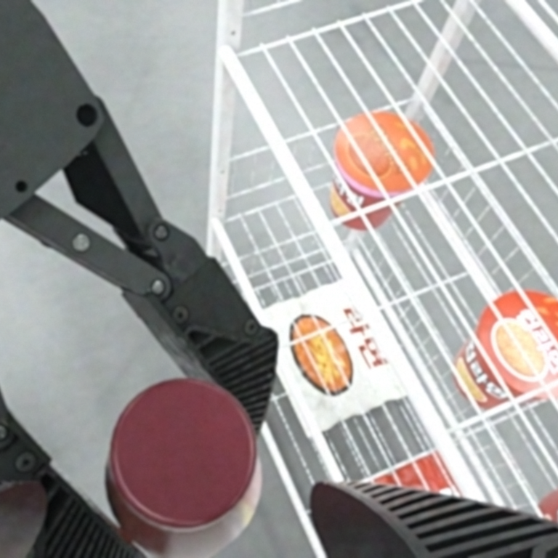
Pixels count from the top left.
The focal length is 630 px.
up/down in my cam frame to face the white wire rack @ <232, 75>
a. up
b. down
a
In which lateral direction, left or right, does the white wire rack @ <232, 75> sit relative to the gripper?
a. right
b. left
a
Quick sanity check: is point <108, 221> closer than 3 centimeters to the end effector tips?
a. No
b. Yes
a
How far is the white wire rack @ <232, 75> in front of your fingers, counting only the gripper's forward direction?
a. 62 centimeters
b. 98 centimeters
c. 39 centimeters
d. 155 centimeters
c
to point at point <74, 495> how must the gripper move in left right and up down
a. 3 centimeters to the left, 2 centimeters down
b. 3 centimeters to the right, 2 centimeters up
c. 3 centimeters to the left, 2 centimeters up
d. 3 centimeters to the right, 2 centimeters down
a
